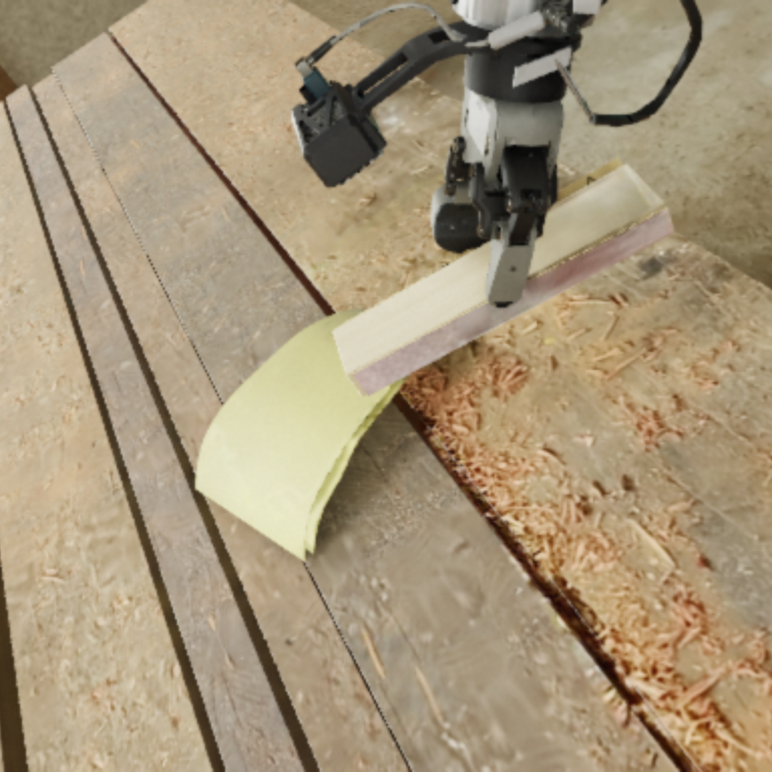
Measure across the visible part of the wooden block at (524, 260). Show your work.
Physical size ≈ 21.4 cm
Edges: (341, 360), (652, 191)
Size in pixels = sqrt((652 - 341)^2 + (360 - 191)^2) = 354 px
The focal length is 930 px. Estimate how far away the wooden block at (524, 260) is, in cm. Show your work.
Depth = focal length * physical size / size in pixels = 930 * 21.4 / 354 = 56.2 cm
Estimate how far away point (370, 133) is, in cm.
46.6
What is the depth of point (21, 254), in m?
1.196
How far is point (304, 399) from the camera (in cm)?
70.0
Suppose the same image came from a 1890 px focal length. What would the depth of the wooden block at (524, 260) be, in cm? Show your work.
Depth = focal length * physical size / size in pixels = 1890 * 21.4 / 354 = 114.3 cm
